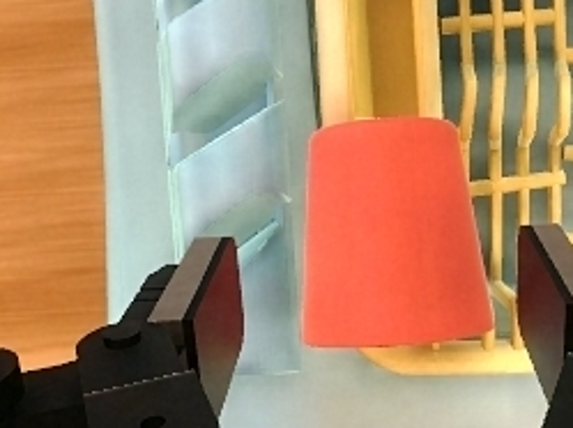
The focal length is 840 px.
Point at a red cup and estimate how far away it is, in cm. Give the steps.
Location: (387, 205)
Opposite edges: (398, 117), (398, 344)
Size in the image = 344 - 117 = 227 px
Real size ≈ 4.6 cm
Distance from the camera = focal length × real size / size in the image = 840 × 4.6 / 227 = 17.0 cm
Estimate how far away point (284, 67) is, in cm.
21.2
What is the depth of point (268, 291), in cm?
20.6
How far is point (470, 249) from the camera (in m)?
0.18
